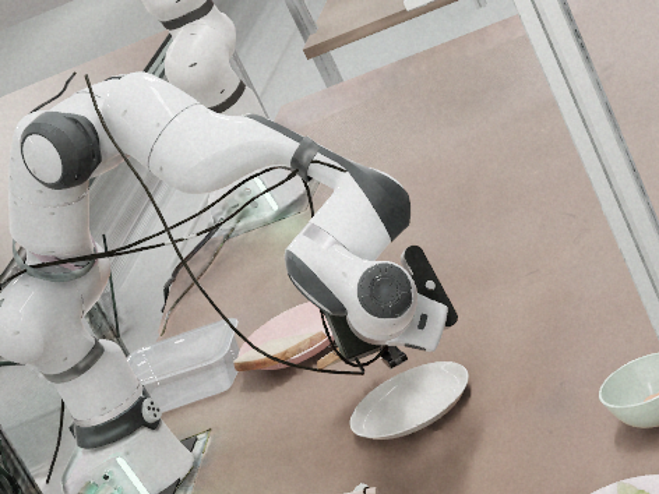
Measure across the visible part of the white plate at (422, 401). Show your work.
True size ≈ 18.5 cm
Edge pixels: (351, 430), (467, 373)
Apparent size = √((467 − 351)² + (430 − 373)²) = 129 px
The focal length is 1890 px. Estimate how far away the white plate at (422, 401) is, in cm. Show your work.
Depth = focal length × true size ÷ apparent size = 1890 × 18.5 ÷ 129 = 271.0 cm
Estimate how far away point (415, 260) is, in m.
2.521
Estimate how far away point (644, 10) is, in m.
3.868
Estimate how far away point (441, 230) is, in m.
3.277
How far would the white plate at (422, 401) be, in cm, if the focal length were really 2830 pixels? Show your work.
Depth = focal length × true size ÷ apparent size = 2830 × 18.5 ÷ 129 = 405.9 cm
